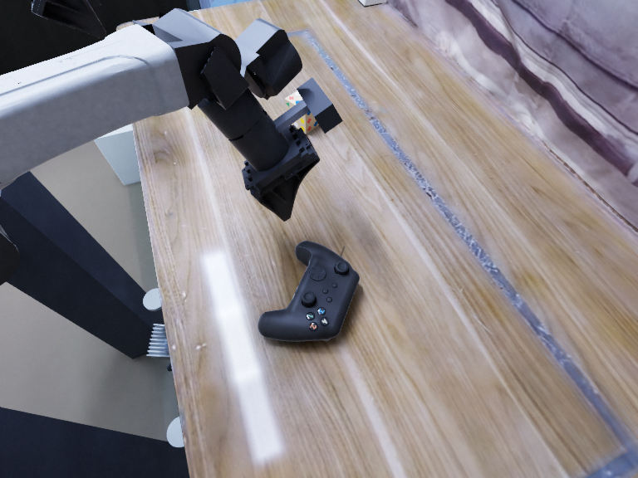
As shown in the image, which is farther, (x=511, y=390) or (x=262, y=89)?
(x=511, y=390)

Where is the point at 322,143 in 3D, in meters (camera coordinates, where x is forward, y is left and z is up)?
(0.698, -0.007, 0.188)

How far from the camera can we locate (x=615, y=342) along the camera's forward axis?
1.582 ft

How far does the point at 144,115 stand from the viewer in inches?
12.27

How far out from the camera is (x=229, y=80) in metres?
0.34

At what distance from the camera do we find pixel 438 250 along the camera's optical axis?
1.846 ft

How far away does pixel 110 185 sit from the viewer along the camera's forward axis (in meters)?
1.79

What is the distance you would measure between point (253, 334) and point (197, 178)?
319mm

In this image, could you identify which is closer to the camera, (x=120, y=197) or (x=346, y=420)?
(x=346, y=420)

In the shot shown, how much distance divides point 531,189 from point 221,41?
56.9 cm

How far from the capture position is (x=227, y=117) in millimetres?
388

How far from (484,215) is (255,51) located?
0.44 meters

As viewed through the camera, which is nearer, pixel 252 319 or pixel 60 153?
pixel 60 153

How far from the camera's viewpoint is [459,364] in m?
0.47

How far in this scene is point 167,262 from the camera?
550mm

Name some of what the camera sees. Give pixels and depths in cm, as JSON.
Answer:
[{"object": "black game controller", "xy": [331, 289], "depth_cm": 47.6}]

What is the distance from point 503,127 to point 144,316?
3.745 ft

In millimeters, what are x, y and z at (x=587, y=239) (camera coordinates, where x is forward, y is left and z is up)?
(574, -434, -1)
